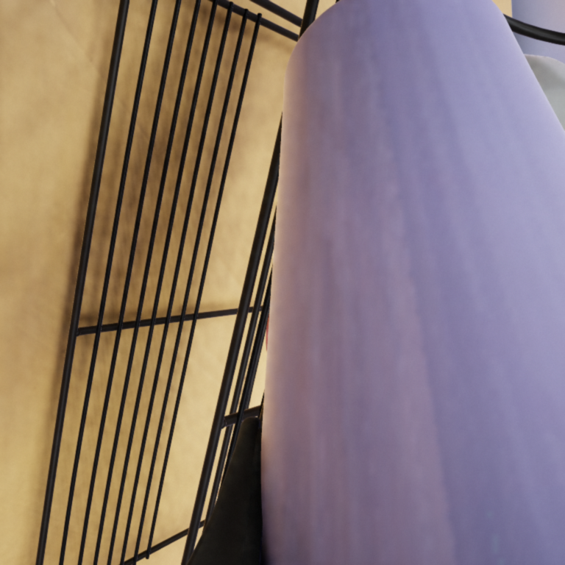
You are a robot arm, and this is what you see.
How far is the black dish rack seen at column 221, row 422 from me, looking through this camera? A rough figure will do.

Its depth is about 11 in.

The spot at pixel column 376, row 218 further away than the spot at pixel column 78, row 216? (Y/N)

N

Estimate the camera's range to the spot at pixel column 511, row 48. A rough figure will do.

The camera is 5 in from the spot at pixel column 511, row 48.

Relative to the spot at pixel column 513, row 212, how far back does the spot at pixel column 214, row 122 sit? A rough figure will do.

12 in.

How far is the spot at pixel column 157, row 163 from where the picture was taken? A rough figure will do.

About 14 in from the camera.

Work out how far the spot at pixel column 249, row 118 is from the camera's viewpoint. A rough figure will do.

Its depth is about 16 in.

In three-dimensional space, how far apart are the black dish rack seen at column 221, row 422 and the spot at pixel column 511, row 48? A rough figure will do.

My estimate is 8 in.

